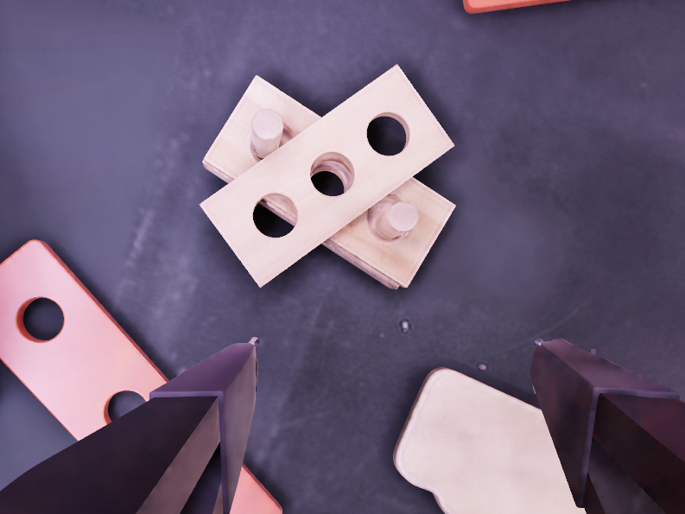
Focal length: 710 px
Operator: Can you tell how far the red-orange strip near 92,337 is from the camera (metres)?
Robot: About 0.206 metres from the camera.
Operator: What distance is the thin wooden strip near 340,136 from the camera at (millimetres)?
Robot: Maybe 202 millimetres.
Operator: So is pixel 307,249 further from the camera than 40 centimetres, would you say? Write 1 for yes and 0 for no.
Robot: 0
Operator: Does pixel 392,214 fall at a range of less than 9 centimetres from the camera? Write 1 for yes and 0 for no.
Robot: 0
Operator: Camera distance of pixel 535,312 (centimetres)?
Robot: I'd say 22.9 centimetres.
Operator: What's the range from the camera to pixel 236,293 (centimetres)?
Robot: 21.8 centimetres or so.
